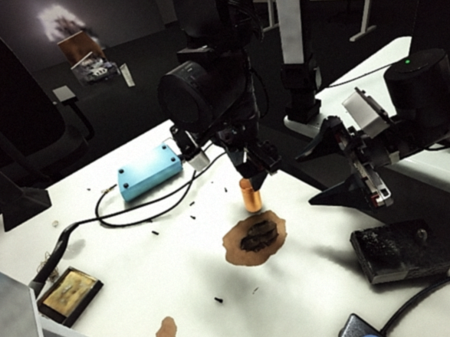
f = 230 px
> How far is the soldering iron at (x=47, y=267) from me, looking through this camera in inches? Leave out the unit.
12.2
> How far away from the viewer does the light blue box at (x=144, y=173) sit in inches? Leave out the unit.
19.5
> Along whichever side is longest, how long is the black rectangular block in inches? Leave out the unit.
4.3
